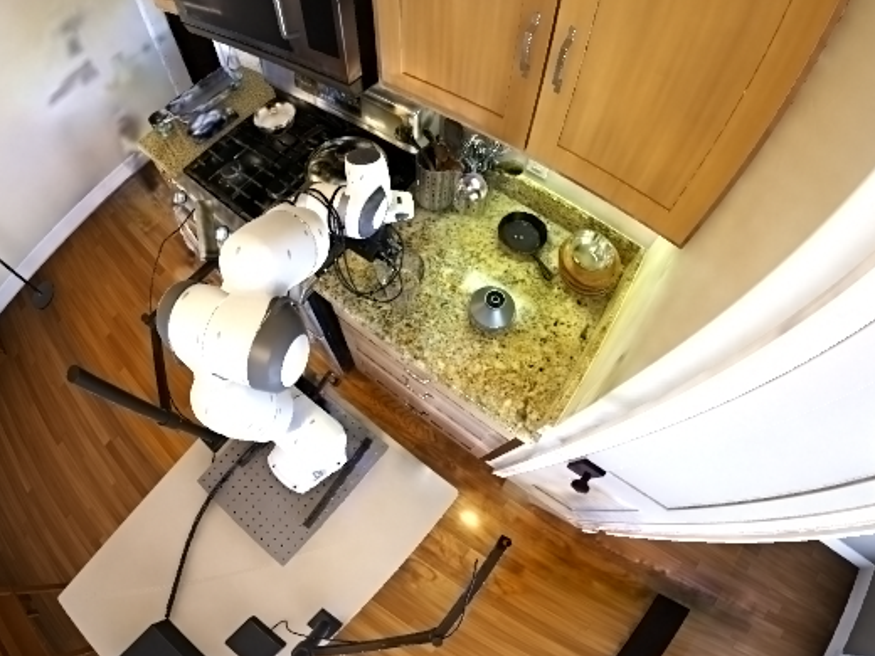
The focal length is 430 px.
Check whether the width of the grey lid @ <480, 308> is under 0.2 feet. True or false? False.
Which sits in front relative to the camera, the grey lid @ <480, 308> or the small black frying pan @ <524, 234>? The grey lid.
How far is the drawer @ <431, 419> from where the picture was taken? 5.7 feet.
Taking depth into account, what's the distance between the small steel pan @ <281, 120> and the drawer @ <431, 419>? 4.5 feet.
